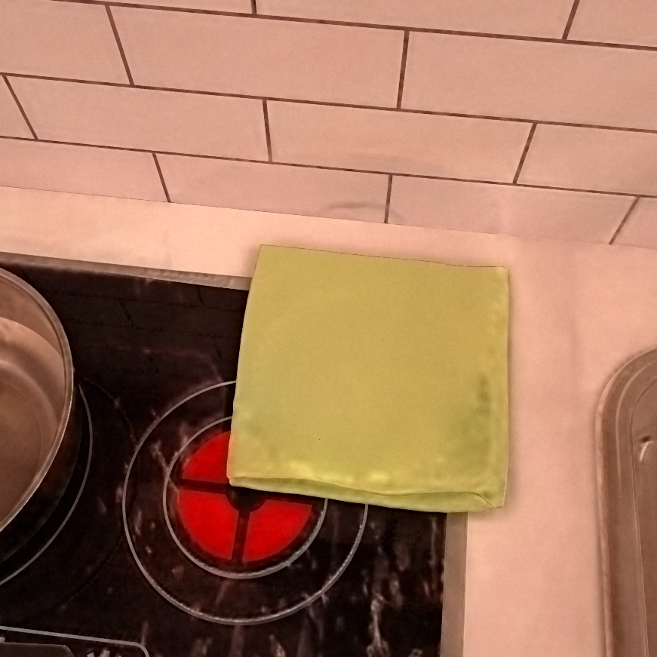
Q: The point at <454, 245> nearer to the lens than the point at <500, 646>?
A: no
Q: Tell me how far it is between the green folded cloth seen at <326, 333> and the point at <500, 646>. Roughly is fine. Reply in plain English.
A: Approximately 13 centimeters.
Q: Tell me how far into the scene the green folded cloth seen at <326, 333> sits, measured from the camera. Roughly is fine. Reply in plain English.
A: Roughly 31 centimeters.
